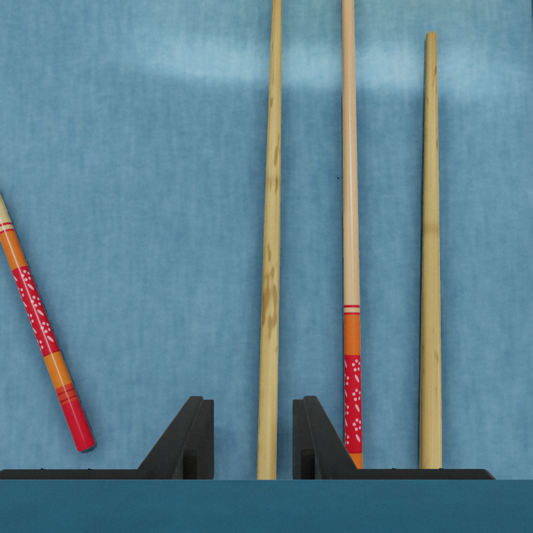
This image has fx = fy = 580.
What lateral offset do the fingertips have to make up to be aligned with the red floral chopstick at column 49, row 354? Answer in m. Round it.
Roughly 0.07 m to the left.
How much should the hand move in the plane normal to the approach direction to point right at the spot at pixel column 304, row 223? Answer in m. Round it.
To line the gripper up with the spot at pixel column 304, row 223 in its own frame, it should move 0.02 m to the right and 0.06 m up.
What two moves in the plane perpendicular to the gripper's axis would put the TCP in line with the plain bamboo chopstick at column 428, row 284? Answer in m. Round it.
Move 0.06 m to the right and 0.04 m up.
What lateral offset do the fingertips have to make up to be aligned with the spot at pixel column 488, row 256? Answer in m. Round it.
Roughly 0.08 m to the right.
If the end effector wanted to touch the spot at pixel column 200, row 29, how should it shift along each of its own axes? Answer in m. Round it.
Measured from the fingertips in the end effector's frame, the spot at pixel column 200, row 29 lies 0.02 m to the left, 0.14 m up and 0.06 m forward.
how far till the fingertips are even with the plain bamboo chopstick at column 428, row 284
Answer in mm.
39 mm ahead.
